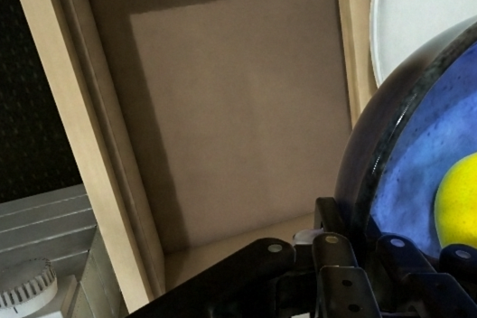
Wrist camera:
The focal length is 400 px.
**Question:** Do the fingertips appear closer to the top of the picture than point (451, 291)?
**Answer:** Yes.

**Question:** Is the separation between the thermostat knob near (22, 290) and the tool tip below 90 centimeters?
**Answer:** Yes.

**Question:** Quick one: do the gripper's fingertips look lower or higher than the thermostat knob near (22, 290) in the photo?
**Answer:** Higher.

